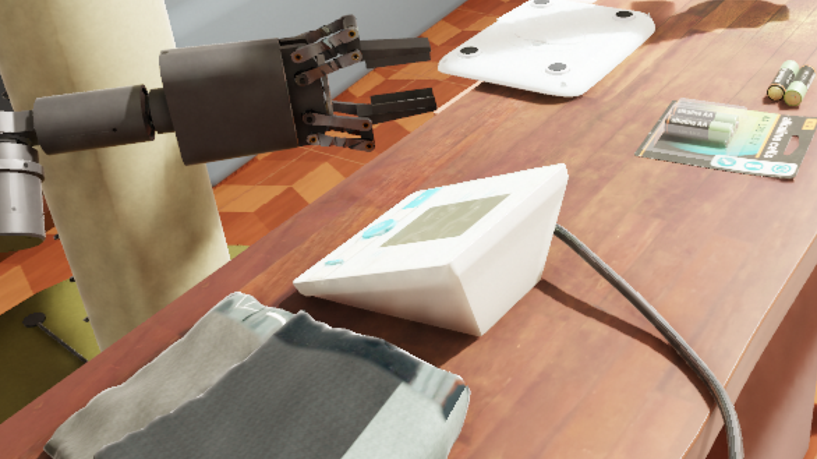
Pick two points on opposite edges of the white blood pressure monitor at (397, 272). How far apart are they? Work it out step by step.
Actual size ≈ 15.0 cm
Opposite edges: (299, 292), (550, 243)
Apparent size = √((550 - 299)² + (292 - 243)²) = 256 px
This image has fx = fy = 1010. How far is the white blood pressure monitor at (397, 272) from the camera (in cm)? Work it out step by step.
Depth = focal length · actual size / apparent size = 1010 · 15.0 / 256 = 59.2 cm
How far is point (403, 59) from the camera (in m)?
0.831
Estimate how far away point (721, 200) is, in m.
0.668
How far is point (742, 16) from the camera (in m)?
0.933
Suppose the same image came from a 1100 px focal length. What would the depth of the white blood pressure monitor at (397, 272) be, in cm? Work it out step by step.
Depth = focal length · actual size / apparent size = 1100 · 15.0 / 256 = 64.5 cm
